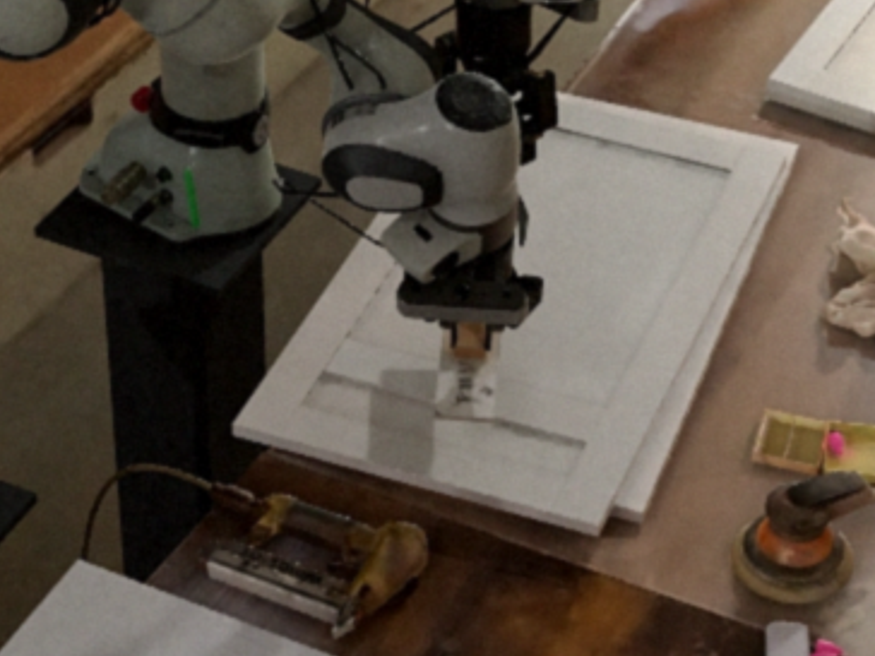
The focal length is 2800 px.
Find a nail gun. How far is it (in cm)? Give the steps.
Position in the image: (280, 580)
Endpoints: (209, 543), (401, 587)
Size in pixels = sqrt((401 - 209)^2 + (587 - 543)^2) = 197 px
Actual size ≈ 19.6 cm
Distance from the camera = focal length * actual size / size in pixels = 2800 * 19.6 / 197 = 278.6 cm
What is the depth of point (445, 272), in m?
2.67
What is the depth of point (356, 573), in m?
2.67
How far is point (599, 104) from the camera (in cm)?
332.1
